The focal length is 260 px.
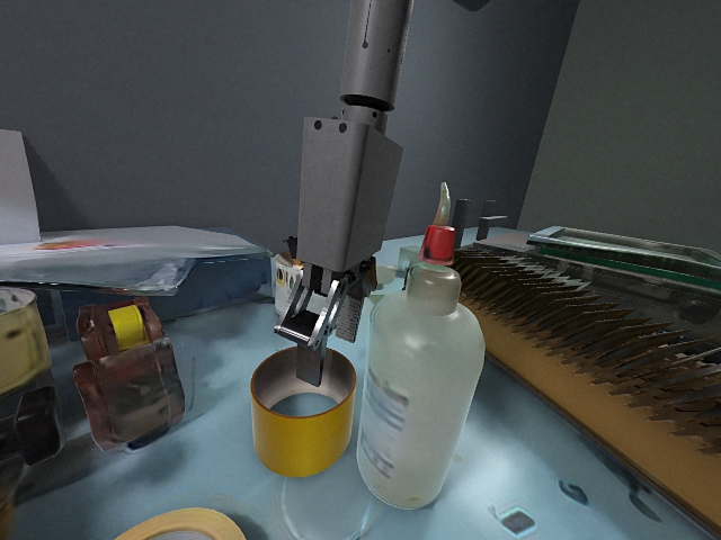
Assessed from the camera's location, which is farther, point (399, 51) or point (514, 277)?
point (514, 277)

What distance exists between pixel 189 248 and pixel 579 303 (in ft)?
1.610

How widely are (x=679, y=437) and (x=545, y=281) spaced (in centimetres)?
18.7

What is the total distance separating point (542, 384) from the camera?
28.7 centimetres

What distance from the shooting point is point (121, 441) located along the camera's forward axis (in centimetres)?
20.9

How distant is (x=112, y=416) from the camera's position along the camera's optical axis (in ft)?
0.638

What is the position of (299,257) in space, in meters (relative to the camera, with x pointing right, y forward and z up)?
(-0.045, 0.189, 0.009)

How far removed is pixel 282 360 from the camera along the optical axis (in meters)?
0.255

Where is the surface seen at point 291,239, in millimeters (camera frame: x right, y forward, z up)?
(-61, 228, 27)

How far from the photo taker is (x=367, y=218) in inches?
7.69

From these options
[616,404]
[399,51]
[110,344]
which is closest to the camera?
[399,51]

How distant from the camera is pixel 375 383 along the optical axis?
163mm

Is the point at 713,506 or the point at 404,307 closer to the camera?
the point at 404,307

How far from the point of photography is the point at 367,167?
16.6 centimetres

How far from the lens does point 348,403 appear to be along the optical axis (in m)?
0.206

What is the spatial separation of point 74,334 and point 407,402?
1.355 ft

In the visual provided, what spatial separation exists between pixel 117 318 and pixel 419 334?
0.862ft

